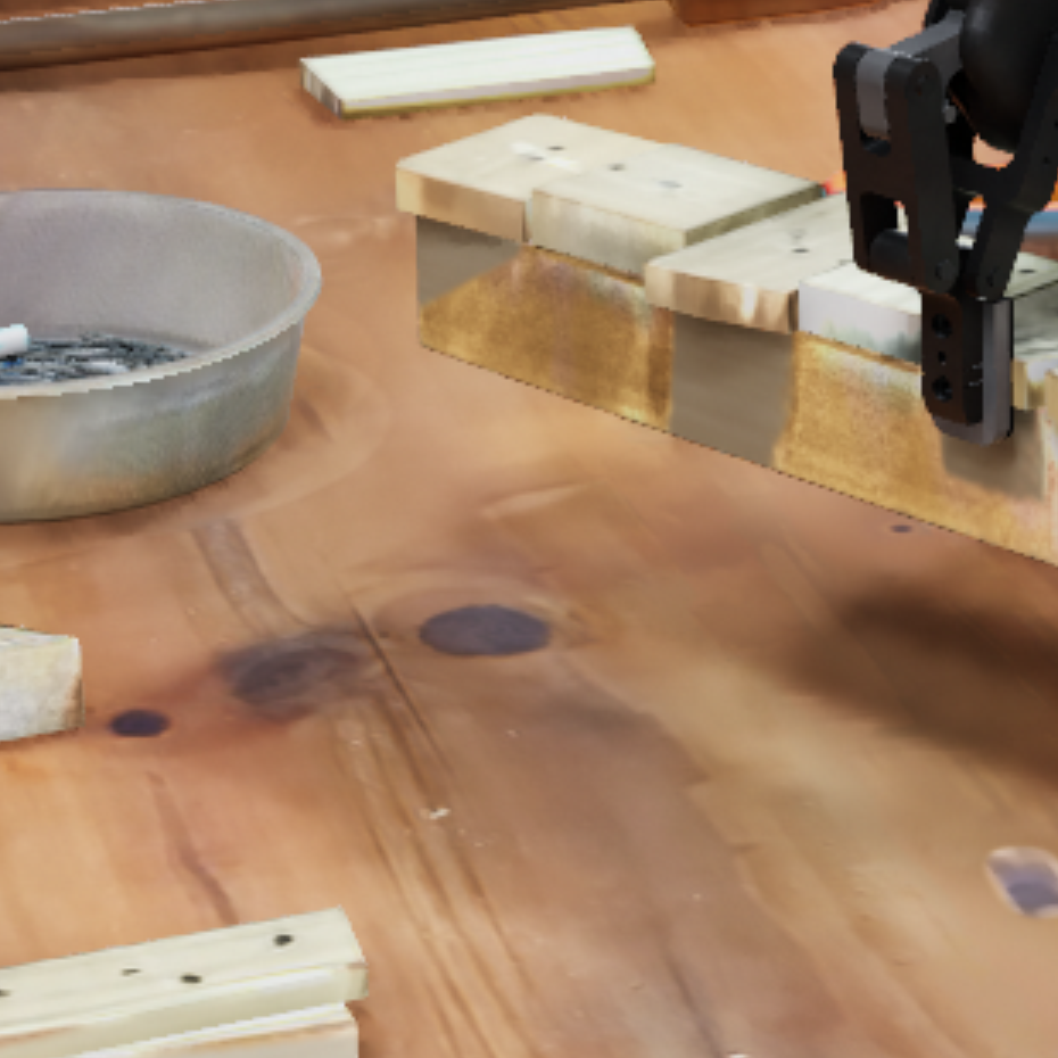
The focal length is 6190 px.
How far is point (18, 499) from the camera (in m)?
1.758
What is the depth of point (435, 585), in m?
1.718
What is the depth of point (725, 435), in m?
1.595
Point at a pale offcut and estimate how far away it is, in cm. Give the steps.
Pixel: (383, 80)
Edge pixels: (307, 91), (651, 54)
Apparent span = √((651 − 307)² + (91 − 54)²) = 346 px
Physical span ≈ 12.0 cm
Distance = focal length × physical span ÷ apparent span = 6190 × 12.0 ÷ 346 = 214.7 cm
